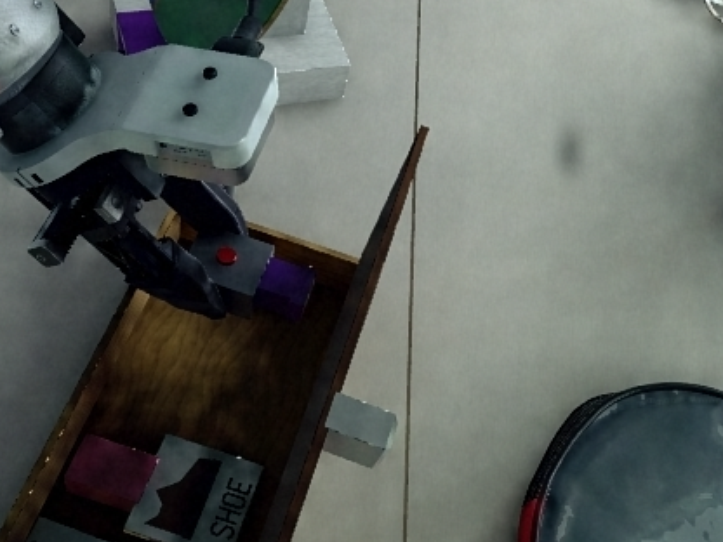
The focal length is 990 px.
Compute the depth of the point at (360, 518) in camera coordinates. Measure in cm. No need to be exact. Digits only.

46

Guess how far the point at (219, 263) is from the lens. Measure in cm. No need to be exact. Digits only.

45

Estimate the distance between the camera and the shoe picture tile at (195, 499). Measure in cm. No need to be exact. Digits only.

43

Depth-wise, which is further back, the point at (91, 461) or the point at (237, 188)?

point at (237, 188)

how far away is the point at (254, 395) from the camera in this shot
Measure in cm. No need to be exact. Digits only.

48

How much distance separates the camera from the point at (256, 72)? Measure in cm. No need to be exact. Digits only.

38

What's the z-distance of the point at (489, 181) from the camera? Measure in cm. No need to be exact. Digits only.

59

